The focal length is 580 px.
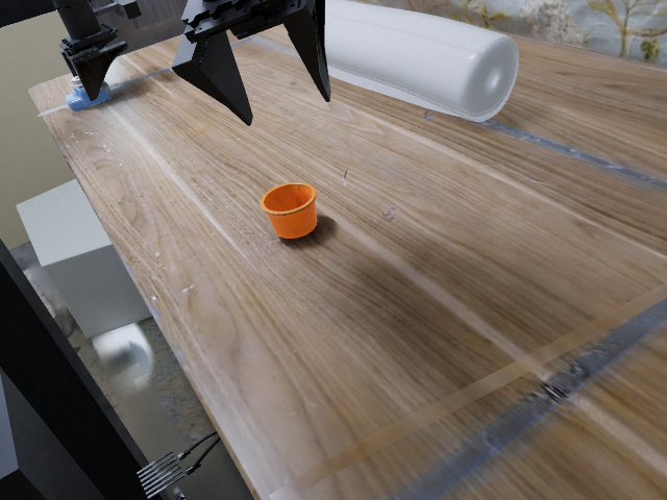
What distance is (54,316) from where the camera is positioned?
6.737 ft

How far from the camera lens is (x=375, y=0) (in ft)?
4.193

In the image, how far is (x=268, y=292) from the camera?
0.560m

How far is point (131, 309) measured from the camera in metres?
1.906

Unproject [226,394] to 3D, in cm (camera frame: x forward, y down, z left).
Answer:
(46.7, 11.7, 8.6)

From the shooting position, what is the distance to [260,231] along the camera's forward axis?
646 mm

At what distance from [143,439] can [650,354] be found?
141.7 cm

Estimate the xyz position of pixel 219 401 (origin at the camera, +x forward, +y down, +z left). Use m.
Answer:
(0.463, 0.122, 0.091)

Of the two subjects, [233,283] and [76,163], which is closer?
[233,283]

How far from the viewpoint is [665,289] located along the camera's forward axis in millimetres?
470

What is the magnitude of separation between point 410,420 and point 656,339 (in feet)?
0.642

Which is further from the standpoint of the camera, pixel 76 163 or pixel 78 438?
pixel 78 438

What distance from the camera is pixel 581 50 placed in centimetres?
87.8

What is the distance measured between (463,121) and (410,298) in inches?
13.57

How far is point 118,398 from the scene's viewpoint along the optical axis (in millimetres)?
1684

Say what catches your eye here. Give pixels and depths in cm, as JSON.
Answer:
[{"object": "white cylinder", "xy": [355, 45], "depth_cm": 86.6}, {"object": "orange cup", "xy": [287, 208], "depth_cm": 65.2}]

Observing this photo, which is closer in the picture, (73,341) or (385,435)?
(385,435)

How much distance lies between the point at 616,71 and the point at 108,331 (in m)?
1.690
